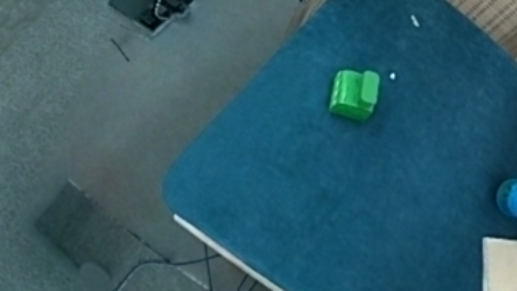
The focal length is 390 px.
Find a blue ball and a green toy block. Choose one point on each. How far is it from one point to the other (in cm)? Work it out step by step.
Blue ball: pixel (509, 204), depth ≈ 62.6 cm
Green toy block: pixel (352, 90), depth ≈ 60.0 cm
Difference in the image plane ≈ 33.2 cm
Depth difference = 62.6 - 60.0 = 2.6 cm
Distance = sqrt(difference in the image plane^2 + depth difference^2) = sqrt(33.2^2 + 2.6^2) = 33.3 cm
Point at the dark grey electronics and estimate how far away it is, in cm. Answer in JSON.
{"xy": [127, 0], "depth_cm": 131.0}
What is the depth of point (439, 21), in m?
0.76
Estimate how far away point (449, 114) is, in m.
0.69
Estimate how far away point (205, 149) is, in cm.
54.4
